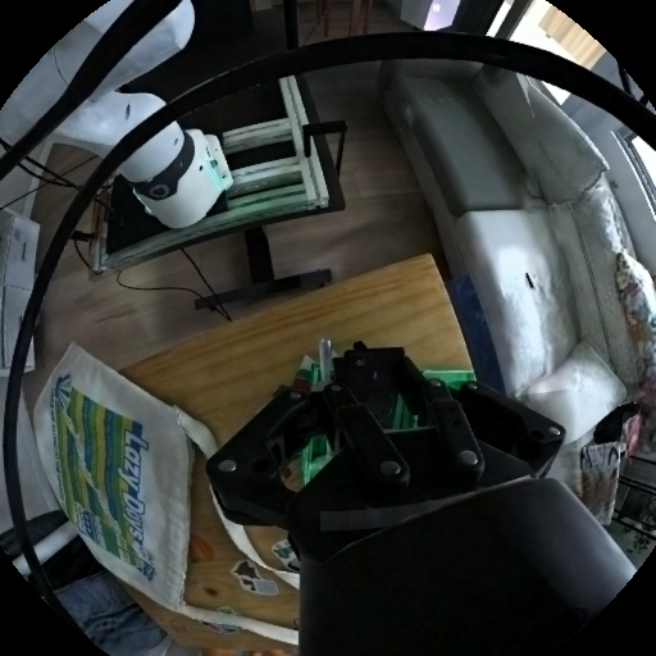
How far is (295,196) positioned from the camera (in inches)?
17.31

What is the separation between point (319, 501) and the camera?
0.205 feet

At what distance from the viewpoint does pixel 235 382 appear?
0.241 meters

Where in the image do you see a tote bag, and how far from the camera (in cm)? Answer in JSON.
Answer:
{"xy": [110, 484], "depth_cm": 21.5}

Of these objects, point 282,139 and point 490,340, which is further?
point 490,340

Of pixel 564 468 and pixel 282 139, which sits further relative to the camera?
pixel 564 468

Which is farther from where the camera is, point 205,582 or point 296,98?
point 296,98

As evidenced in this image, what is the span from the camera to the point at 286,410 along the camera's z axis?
4.04 inches

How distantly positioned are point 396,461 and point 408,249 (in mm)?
1309

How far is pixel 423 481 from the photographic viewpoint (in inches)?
2.67

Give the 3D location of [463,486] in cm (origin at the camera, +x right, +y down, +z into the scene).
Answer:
(4.0, 4.6, 6.3)

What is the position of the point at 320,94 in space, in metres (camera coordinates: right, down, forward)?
(-0.047, -1.552, 1.332)

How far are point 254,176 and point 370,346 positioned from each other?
1.308ft

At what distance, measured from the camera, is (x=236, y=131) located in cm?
44.7

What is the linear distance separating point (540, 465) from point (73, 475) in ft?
1.574

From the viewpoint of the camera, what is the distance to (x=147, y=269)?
3.919 feet

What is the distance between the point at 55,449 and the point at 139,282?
1.222m

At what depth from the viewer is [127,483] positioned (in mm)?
218

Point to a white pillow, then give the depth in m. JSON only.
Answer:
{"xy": [577, 377], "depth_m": 0.768}
